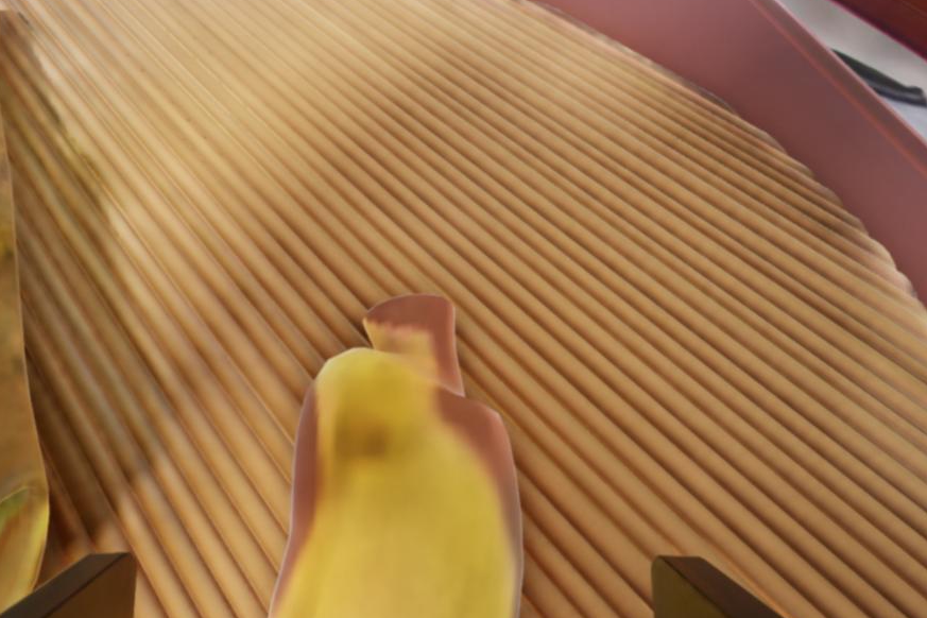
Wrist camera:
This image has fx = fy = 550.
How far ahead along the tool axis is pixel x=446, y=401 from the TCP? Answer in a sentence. The approach-axis offset between the TCP and pixel x=446, y=401 is 3.3 cm.
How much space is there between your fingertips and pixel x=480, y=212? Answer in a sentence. The gap from the gripper tips to pixel x=480, y=212 is around 13.2 cm.
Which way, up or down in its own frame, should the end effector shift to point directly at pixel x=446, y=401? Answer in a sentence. In the gripper's own frame, pointing straight at pixel x=446, y=401 requires the gripper to move up.
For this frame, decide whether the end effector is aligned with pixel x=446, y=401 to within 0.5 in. No.
